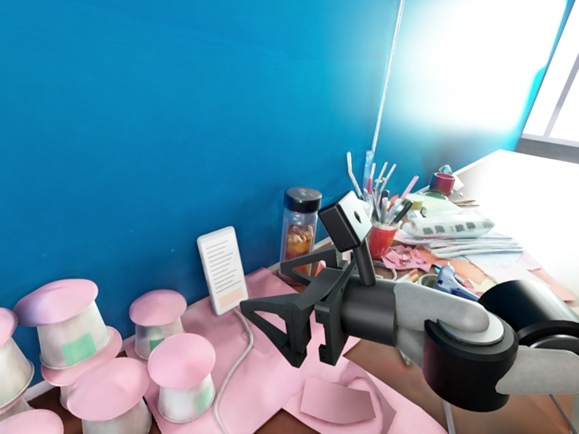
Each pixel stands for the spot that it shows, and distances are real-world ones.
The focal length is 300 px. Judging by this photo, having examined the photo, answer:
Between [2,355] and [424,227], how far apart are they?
31.70 inches

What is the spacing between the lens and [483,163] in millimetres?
1756

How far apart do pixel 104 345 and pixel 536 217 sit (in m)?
1.300

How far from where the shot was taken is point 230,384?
0.413 metres

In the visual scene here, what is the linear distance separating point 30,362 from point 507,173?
6.383 feet

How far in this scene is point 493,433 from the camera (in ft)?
1.268

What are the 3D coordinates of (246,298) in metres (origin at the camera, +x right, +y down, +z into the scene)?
(-0.080, 0.150, 0.564)

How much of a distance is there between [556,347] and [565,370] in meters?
0.015

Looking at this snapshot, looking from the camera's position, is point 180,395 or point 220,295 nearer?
point 180,395

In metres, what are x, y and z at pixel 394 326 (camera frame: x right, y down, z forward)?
(0.088, 0.092, 0.257)

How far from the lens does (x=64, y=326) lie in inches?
12.88

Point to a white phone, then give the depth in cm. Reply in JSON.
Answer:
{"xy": [220, 264], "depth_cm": 52.3}

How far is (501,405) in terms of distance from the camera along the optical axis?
20.6cm

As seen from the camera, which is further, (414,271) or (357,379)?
(414,271)

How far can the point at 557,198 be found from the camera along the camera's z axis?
127.7 cm

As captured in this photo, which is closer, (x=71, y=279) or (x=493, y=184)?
(x=71, y=279)

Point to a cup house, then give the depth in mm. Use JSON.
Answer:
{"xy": [76, 318], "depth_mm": 333}

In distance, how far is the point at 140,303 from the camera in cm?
43.2

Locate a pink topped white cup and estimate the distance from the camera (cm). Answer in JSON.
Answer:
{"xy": [192, 386], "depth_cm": 33.6}

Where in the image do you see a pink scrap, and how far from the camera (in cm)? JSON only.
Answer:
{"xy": [321, 393], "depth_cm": 40.6}

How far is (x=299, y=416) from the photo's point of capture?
38.3 cm
